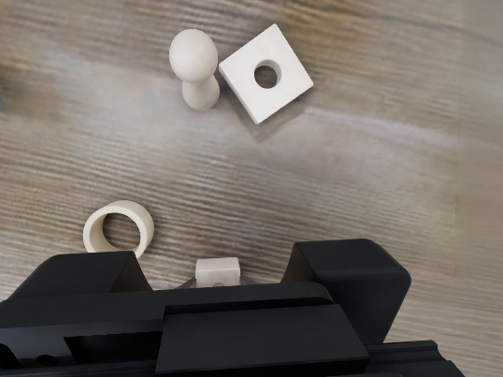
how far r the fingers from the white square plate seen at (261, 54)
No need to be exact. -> Approx. 15cm
